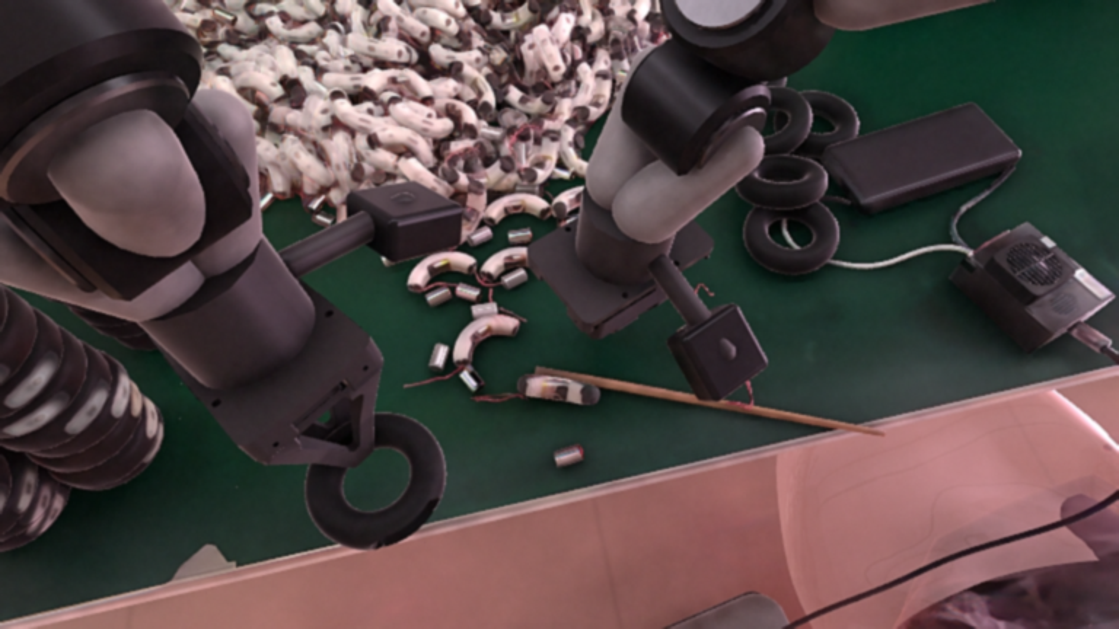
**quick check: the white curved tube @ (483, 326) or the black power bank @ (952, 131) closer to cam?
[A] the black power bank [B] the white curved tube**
B

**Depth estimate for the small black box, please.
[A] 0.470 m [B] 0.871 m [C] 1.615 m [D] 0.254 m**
A

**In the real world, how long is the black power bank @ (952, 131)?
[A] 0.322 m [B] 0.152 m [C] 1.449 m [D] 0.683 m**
B

